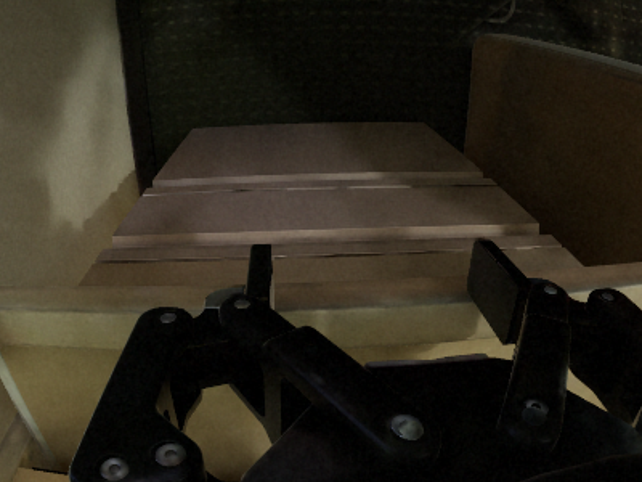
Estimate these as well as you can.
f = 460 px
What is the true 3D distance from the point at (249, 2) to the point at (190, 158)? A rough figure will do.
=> 33cm
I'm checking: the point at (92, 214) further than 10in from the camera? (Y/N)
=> Y
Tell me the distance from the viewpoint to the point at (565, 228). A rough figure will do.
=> 48cm
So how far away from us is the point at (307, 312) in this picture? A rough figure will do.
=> 16cm
